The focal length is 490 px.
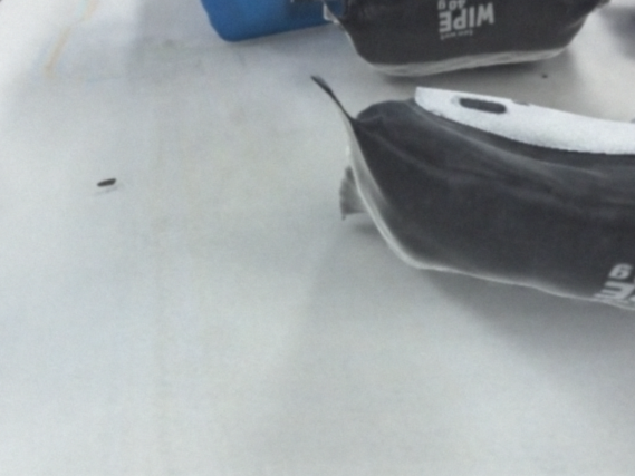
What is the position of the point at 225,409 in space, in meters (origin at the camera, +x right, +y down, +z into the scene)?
(-0.021, 0.039, 0.112)

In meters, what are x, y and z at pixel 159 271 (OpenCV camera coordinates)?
(-0.049, 0.010, 0.152)

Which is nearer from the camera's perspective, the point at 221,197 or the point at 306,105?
the point at 221,197

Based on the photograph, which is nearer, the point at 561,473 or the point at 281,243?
the point at 561,473

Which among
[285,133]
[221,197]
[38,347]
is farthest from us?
[285,133]

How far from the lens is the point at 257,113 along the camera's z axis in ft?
0.760

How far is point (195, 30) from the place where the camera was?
0.349 m

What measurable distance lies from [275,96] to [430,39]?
3.17 inches

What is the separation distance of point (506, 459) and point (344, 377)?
3.8 centimetres

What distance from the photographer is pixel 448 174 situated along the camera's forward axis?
0.239 feet

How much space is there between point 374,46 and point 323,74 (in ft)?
0.173

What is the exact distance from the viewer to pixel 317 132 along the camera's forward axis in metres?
0.210

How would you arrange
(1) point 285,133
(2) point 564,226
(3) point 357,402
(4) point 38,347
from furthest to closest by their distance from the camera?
(1) point 285,133 → (4) point 38,347 → (3) point 357,402 → (2) point 564,226

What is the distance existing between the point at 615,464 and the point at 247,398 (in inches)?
3.01

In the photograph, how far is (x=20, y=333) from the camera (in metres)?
0.139

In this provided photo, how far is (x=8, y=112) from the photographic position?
271mm

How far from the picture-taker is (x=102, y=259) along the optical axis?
0.526 feet

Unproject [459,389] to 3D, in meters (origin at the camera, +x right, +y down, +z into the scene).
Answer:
(0.032, 0.034, 0.109)

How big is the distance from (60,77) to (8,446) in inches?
10.20

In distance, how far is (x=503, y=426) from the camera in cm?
10.1

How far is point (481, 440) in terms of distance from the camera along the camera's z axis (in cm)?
9.9

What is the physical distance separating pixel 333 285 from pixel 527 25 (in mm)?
134

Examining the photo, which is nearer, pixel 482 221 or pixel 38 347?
pixel 482 221
